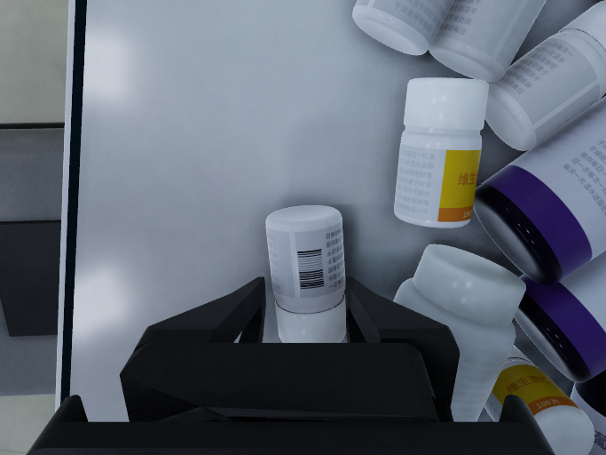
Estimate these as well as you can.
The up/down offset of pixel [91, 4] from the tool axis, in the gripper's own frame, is 11 cm up.
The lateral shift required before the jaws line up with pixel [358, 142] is 2 cm right.
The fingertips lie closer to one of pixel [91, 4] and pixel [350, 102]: pixel [350, 102].
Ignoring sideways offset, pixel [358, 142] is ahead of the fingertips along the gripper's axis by 2 cm.
